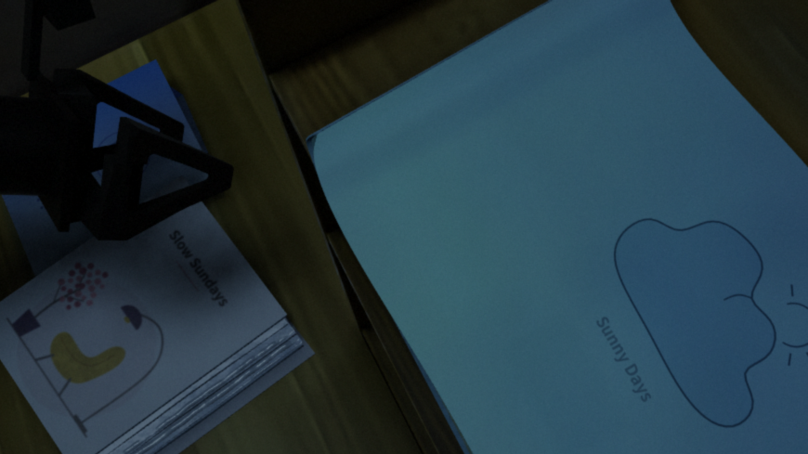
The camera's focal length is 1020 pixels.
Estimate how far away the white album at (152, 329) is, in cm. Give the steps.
Physical size ≈ 18.3 cm
Endpoints: (37, 415), (247, 261)
Size in pixels = sqrt((247 - 37)^2 + (415 - 261)^2) = 260 px
Depth = focal length * physical size / size in pixels = 1020 * 18.3 / 260 = 71.8 cm
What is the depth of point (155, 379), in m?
0.718
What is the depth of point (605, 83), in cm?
37.7
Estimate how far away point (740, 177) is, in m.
0.354
